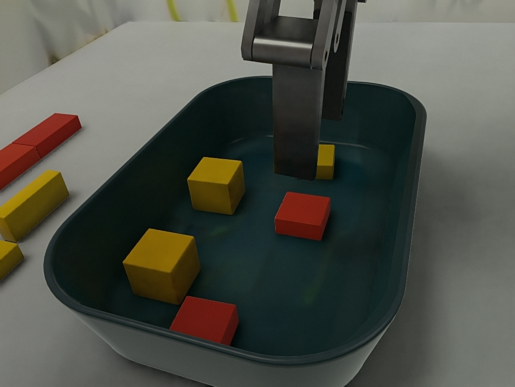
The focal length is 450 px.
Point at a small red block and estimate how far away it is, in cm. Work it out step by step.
Location: (310, 219)
Endpoints: (278, 211), (327, 219)
Span in the image = √((327 − 278)² + (219 − 211)²) = 50 px
Real span ≈ 3.2 cm
Depth = focal length × real span / span in the image = 450 × 3.2 / 50 = 28.8 cm
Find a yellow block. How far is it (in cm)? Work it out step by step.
Location: (41, 199)
Endpoints: (19, 191), (43, 218)
Span in the image = √((43 − 19)² + (218 − 191)²) = 36 px
Real span ≈ 2.5 cm
Depth = focal length × real span / span in the image = 450 × 2.5 / 36 = 31.2 cm
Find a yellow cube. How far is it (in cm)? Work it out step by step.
Location: (174, 264)
Endpoints: (126, 256), (198, 273)
Span in the image = √((198 − 126)² + (273 − 256)²) = 74 px
Real span ≈ 4.2 cm
Depth = focal length × real span / span in the image = 450 × 4.2 / 74 = 25.5 cm
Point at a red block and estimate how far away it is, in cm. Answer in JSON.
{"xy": [43, 141], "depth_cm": 39.1}
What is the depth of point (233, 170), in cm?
30.1
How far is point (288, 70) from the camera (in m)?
0.190
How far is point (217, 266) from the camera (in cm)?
26.8
